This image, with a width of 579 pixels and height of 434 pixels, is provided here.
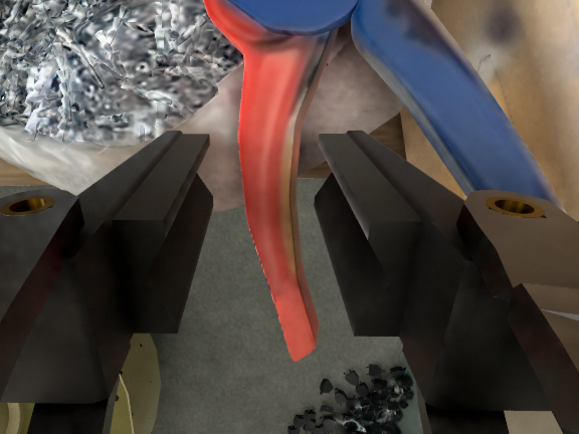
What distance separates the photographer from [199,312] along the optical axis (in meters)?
0.91

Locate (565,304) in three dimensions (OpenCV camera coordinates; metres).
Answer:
(0.020, 0.007, 0.030)

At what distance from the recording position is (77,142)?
0.12 m

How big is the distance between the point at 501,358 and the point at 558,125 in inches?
3.65

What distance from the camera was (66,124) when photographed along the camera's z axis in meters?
0.12

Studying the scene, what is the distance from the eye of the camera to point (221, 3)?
0.10 metres

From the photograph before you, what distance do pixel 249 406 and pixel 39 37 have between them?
0.98 metres

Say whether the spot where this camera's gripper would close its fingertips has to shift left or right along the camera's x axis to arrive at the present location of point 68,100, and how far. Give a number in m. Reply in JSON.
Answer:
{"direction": "left", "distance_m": 0.065}

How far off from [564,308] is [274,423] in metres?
1.06

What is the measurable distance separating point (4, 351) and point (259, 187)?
83mm

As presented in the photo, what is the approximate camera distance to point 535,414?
95.3 cm

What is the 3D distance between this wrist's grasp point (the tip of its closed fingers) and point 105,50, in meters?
0.07

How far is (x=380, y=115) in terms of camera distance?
0.433 feet

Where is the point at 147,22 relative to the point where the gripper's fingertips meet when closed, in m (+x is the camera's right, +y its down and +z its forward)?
(-0.039, -0.050, 0.012)

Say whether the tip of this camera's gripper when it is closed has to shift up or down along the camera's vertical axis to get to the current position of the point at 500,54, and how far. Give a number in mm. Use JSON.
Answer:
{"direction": "up", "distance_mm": 40}

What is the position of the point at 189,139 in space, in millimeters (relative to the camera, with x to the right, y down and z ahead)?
(-26, -20, 95)

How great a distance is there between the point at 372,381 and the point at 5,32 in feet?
3.28

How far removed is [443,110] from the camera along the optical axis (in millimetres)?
94

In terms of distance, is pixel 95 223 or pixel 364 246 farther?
pixel 364 246

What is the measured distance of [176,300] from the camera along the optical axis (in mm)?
64

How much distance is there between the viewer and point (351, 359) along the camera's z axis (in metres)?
0.95

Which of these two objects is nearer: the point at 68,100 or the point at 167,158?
the point at 167,158

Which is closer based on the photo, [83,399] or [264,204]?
[83,399]

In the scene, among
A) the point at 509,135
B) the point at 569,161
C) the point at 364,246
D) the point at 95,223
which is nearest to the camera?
the point at 95,223

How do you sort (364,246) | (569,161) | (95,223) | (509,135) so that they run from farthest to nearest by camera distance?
1. (569,161)
2. (509,135)
3. (364,246)
4. (95,223)

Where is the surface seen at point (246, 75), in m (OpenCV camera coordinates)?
(-0.012, -0.039, 0.102)

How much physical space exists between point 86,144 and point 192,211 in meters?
0.06
